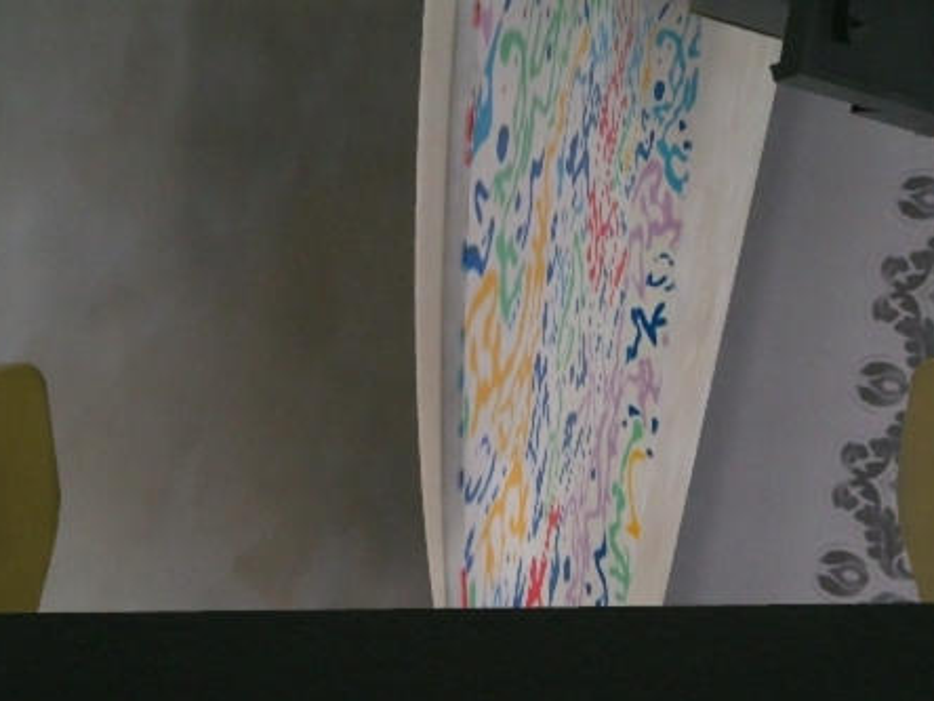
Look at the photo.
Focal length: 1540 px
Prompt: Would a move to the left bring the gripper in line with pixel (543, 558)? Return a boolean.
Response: false

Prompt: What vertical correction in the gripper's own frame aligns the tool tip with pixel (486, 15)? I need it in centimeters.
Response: 2.0 centimeters up

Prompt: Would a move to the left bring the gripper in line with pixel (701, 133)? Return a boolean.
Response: false

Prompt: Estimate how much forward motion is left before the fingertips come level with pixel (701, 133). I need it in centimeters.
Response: 27.7 centimeters

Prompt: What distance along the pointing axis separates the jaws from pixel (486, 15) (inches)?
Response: 2.5 inches

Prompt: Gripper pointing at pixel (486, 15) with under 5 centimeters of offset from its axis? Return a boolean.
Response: true

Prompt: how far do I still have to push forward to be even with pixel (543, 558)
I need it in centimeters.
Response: 11.6 centimeters

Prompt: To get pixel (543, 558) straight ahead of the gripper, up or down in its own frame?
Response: down

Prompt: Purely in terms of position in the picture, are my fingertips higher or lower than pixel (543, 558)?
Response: higher

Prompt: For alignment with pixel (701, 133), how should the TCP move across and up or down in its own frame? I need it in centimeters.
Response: 5.7 centimeters right / 5.6 centimeters down

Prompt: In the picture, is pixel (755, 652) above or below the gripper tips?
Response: below

